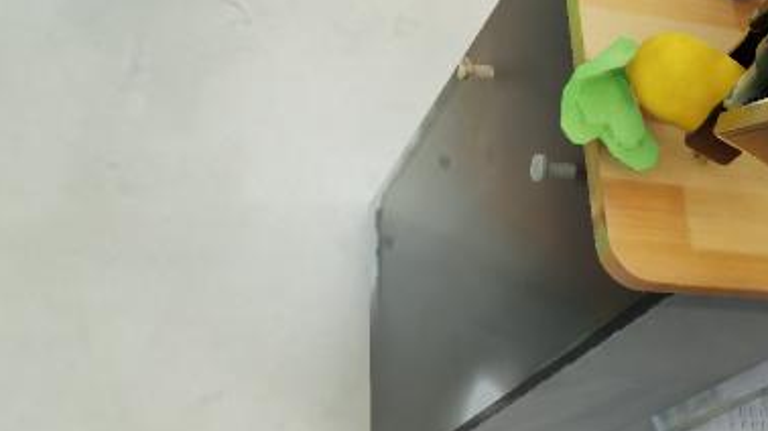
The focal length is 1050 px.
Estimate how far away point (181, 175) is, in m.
1.002
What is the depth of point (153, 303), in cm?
93.5
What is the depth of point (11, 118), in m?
0.972
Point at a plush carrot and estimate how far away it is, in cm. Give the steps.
Position in the image: (685, 82)
Edges: (599, 54), (689, 131)
Size in pixels = √((689 − 599)² + (131 − 54)²) = 118 px
True size ≈ 5.0 cm
Depth = focal length × true size ÷ size in pixels = 1050 × 5.0 ÷ 118 = 44.5 cm
